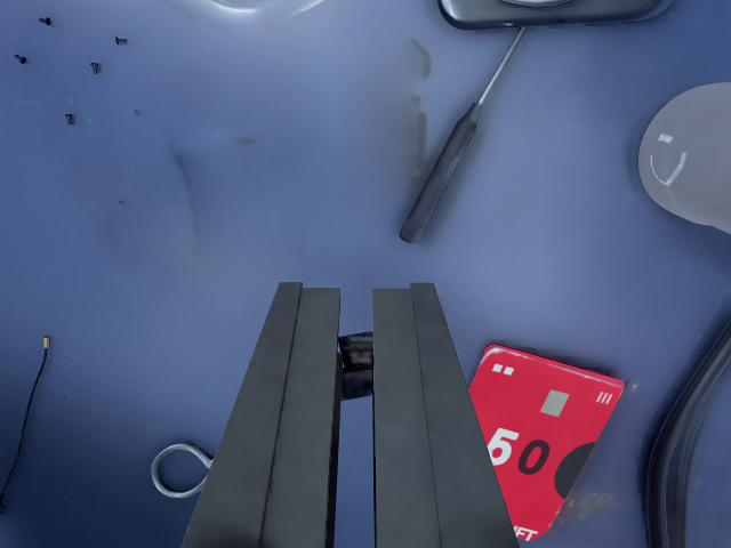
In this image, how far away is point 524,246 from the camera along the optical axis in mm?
207

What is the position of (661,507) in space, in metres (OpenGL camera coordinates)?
(0.122, -0.096, -0.232)

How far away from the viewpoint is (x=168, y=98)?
19.1 cm

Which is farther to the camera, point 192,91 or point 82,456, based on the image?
point 82,456

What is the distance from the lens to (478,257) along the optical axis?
209mm

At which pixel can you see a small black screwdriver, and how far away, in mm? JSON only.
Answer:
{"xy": [455, 158], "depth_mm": 189}

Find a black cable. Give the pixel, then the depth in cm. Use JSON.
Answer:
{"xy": [676, 424], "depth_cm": 21.8}

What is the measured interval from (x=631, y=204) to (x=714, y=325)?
0.06 meters

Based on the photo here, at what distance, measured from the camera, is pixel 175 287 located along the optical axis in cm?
21.3

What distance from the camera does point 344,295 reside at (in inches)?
8.42

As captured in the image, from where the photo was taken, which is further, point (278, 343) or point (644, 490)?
point (644, 490)

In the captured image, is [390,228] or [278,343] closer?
[278,343]

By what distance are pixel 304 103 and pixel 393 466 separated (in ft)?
0.47

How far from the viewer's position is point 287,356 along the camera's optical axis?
0.308 ft

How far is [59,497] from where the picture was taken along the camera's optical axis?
0.805 feet

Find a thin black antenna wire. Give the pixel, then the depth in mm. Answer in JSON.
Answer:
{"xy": [46, 340], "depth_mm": 218}

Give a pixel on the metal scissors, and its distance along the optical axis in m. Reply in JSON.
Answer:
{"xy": [208, 461], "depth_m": 0.235}

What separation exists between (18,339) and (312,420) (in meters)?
0.19

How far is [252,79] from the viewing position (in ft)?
0.62

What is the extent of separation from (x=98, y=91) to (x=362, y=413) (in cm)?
15.3

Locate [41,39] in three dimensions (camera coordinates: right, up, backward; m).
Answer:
(-0.106, 0.077, -0.185)
